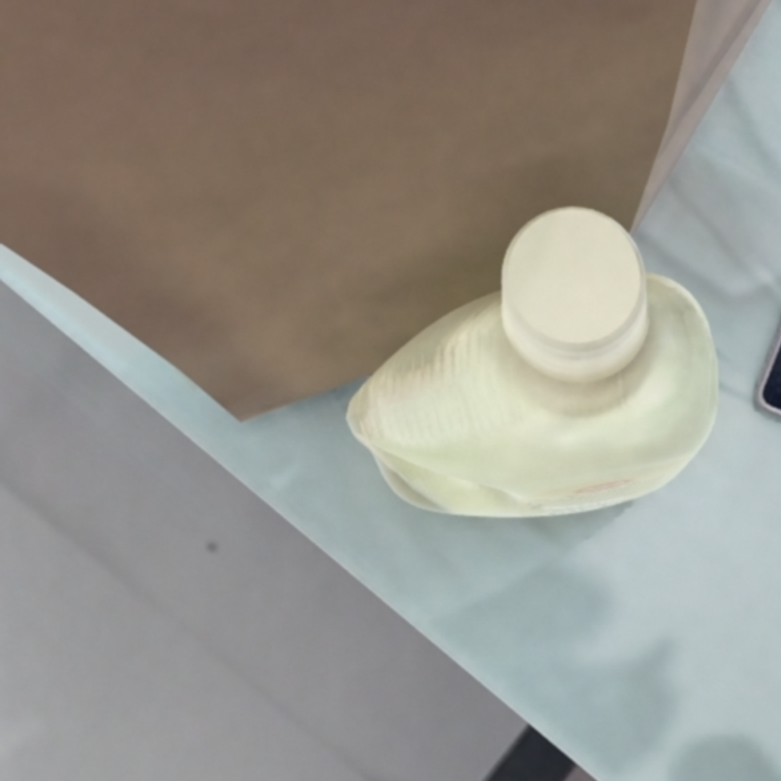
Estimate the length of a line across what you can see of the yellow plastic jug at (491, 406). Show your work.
Actual span ≈ 16.0 cm
Opposite edges: (349, 424), (718, 379)
Span in pixels = √((718 - 349)² + (424 - 379)²) = 372 px
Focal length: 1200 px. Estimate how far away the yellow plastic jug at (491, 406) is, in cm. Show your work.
Distance = focal length × actual span / span in pixels = 1200 × 16.0 / 372 = 51.6 cm
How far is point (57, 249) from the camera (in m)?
0.40
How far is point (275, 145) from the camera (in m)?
0.37
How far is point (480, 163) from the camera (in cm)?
43.3
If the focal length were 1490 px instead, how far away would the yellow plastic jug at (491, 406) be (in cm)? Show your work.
Distance = focal length × actual span / span in pixels = 1490 × 16.0 / 372 = 64.1 cm
